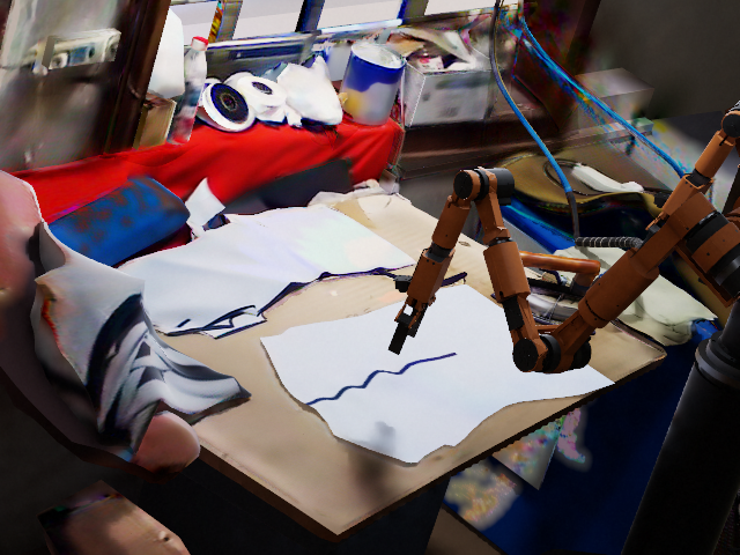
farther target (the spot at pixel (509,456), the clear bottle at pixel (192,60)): the spot at pixel (509,456)
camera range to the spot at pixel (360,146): 5.3 m
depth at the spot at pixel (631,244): 5.2 m
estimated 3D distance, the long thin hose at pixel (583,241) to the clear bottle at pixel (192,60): 0.9 m
